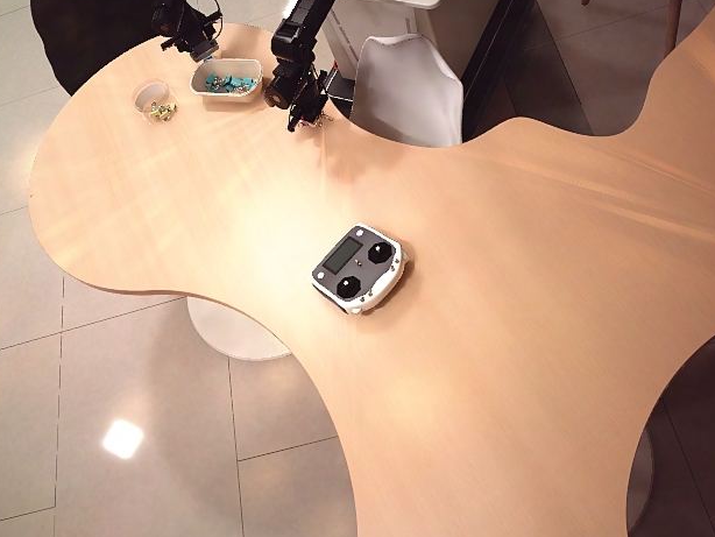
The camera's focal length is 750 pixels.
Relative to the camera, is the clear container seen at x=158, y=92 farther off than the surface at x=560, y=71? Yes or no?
No
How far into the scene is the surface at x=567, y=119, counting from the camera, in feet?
Maybe 8.2 feet.
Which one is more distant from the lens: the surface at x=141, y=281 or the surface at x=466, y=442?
I think the surface at x=141, y=281.
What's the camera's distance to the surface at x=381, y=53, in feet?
Depth: 5.9 feet.
